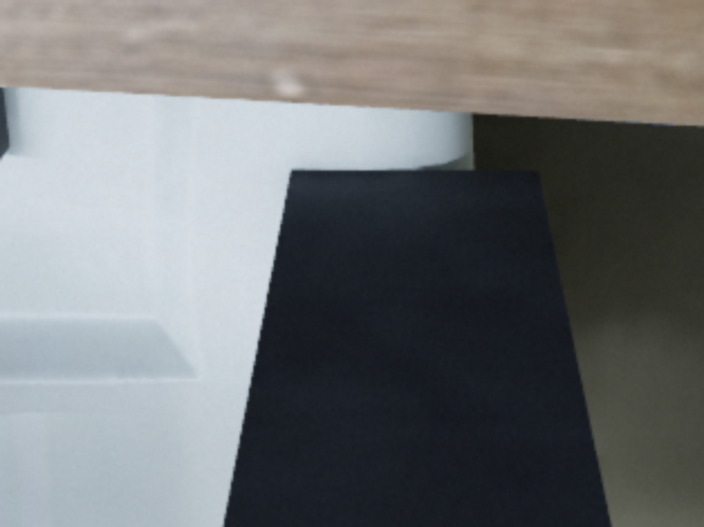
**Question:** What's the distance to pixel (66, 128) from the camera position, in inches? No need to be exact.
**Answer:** 37 inches

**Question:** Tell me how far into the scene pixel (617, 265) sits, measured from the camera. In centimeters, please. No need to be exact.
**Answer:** 133 centimeters

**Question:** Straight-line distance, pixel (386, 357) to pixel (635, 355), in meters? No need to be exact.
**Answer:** 0.70 meters

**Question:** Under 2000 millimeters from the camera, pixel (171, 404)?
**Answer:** yep

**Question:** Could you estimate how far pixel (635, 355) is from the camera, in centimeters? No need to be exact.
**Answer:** 136 centimeters

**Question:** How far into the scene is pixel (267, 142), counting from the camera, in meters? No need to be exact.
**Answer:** 0.92 meters

